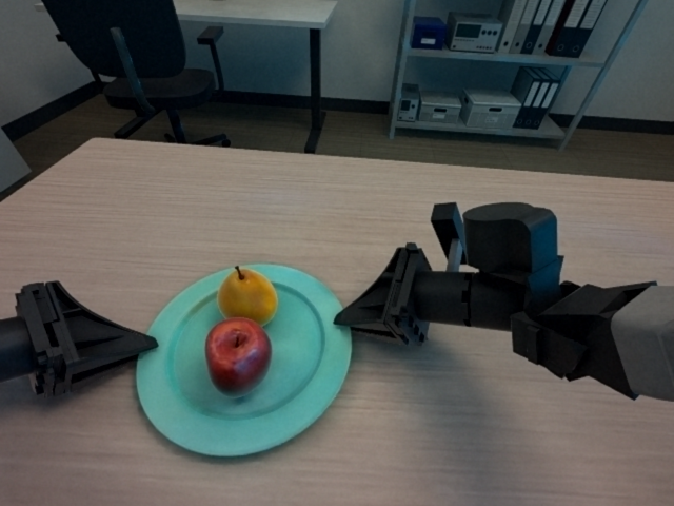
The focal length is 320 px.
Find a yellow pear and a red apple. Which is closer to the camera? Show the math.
Yellow pear: at (253, 290), depth ≈ 34.9 cm
Red apple: at (239, 369), depth ≈ 28.6 cm
Compare the depths: 28.6 < 34.9
Answer: red apple
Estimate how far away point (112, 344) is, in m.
0.337
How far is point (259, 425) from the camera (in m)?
0.308
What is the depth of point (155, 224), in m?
0.540
